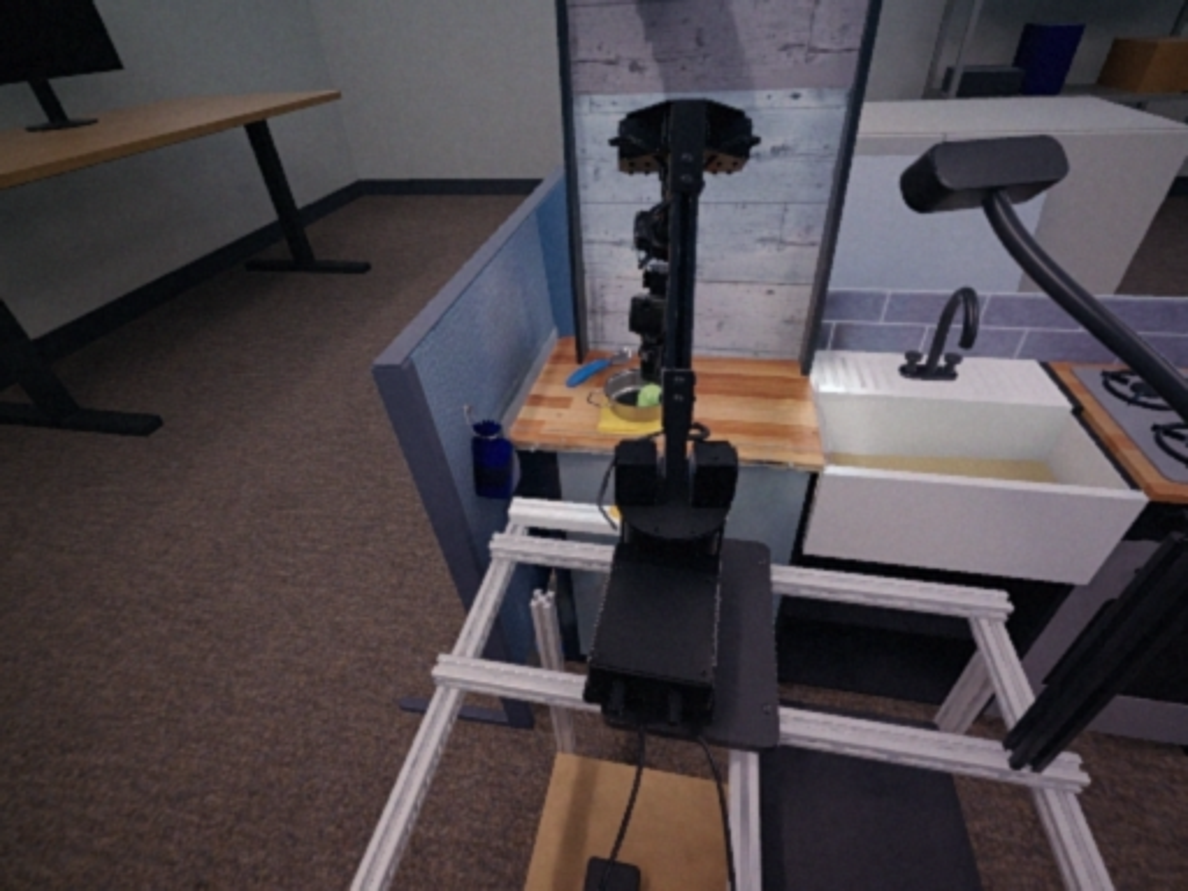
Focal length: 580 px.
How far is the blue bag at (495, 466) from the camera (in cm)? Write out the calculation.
Actual size ≈ 6.2 cm
Opposite edges: (495, 450), (495, 498)
Size in the image = 498 − 450 = 48 px
Distance = focal length × actual size / size in the image = 580 × 6.2 / 48 = 74.9 cm
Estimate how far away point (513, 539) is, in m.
0.602
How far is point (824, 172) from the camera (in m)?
0.708
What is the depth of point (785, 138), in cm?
69.2
